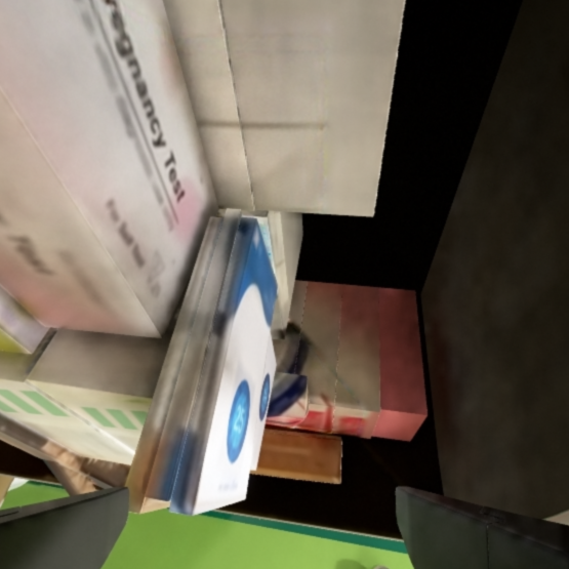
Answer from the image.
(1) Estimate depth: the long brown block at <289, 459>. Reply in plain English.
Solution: The depth of the long brown block at <289, 459> is 0.401 metres.
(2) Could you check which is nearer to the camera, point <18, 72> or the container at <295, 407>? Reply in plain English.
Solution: When point <18, 72> and the container at <295, 407> are compared by distance to the camera, the closer is point <18, 72>.
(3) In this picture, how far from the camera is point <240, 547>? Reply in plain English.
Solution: Measured from the camera, point <240, 547> is 1.115 metres away.
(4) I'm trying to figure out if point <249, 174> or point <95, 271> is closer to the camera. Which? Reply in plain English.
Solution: Depth-wise, of point <249, 174> and point <95, 271>, the nearer is point <95, 271>.
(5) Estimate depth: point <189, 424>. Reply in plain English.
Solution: Point <189, 424> lies at roughly 0.154 metres from the camera.
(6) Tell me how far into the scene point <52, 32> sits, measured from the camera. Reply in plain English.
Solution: The z-distance from the camera to point <52, 32> is 0.094 metres.
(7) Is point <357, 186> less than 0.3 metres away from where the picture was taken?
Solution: Yep
